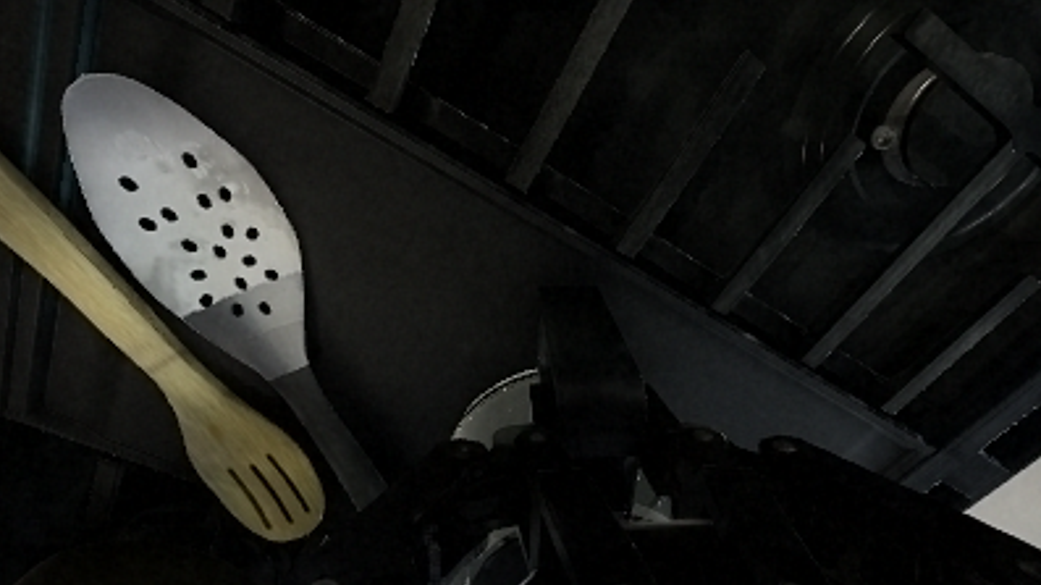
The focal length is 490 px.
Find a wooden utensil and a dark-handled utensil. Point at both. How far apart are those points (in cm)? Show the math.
Wooden utensil: pixel (268, 478), depth ≈ 27.1 cm
Dark-handled utensil: pixel (106, 124), depth ≈ 18.3 cm
Difference in the image plane ≈ 15.3 cm
Depth difference = 27.1 - 18.3 = 8.8 cm
Distance = √(difference in the image plane² + depth difference²) = √(15.3² + 8.8²) = 17.7 cm
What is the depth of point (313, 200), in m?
0.213
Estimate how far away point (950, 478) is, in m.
0.295
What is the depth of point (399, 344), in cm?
24.8
